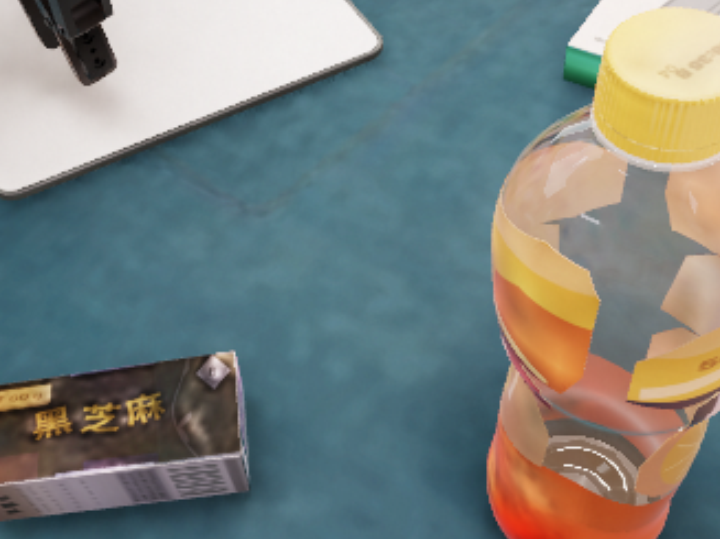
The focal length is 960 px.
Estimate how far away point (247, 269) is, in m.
0.45
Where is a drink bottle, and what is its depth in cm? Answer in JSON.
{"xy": [613, 234], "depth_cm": 20.6}
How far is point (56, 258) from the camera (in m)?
0.46
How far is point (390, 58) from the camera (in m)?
0.53
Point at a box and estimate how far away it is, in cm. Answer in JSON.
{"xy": [29, 452], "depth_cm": 35.7}
